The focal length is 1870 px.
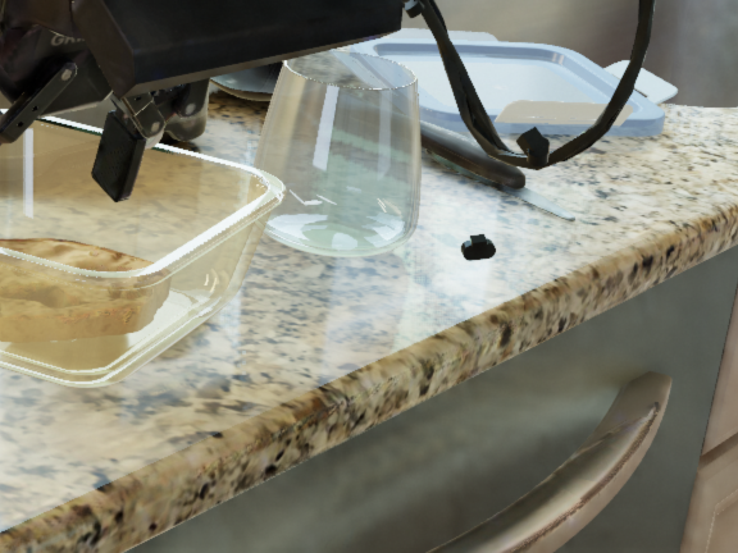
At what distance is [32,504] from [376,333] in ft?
0.741

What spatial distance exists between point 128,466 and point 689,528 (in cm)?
64.4

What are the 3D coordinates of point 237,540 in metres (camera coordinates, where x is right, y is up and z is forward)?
(-0.056, -0.114, 0.801)

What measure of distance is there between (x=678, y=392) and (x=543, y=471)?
0.157 meters

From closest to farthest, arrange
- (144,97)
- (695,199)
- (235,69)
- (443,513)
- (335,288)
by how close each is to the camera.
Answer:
(235,69) → (144,97) → (335,288) → (443,513) → (695,199)

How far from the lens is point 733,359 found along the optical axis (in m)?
1.215

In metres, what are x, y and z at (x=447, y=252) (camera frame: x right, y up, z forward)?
(0.040, 0.012, 0.952)

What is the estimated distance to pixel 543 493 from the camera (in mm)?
950

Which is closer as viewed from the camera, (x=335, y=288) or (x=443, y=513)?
(x=335, y=288)

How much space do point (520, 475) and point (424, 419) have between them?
129 millimetres

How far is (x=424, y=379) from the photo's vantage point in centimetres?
83.7

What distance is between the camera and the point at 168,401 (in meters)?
0.754

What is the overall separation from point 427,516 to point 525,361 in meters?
0.099

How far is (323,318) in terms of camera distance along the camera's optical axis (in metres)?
0.853

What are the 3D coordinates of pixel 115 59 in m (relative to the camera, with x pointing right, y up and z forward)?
(-0.087, 0.075, 0.644)

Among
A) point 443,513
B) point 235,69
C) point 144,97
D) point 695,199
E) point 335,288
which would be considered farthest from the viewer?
point 695,199

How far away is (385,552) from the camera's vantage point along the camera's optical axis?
917mm

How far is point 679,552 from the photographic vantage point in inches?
49.63

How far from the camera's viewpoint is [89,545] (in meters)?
0.670

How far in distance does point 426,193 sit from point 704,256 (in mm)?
165

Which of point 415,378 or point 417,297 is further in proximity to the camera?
point 417,297

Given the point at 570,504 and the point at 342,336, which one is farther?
the point at 570,504

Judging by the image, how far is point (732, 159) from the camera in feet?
3.834
